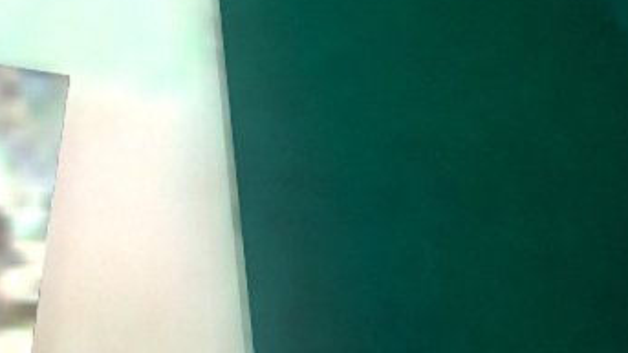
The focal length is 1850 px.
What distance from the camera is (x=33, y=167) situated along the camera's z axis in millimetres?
195

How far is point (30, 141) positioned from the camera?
0.197 metres

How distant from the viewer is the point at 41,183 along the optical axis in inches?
7.61

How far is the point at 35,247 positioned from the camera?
188 mm

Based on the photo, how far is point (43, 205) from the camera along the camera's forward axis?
0.192 m

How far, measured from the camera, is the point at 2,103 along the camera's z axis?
0.199 metres
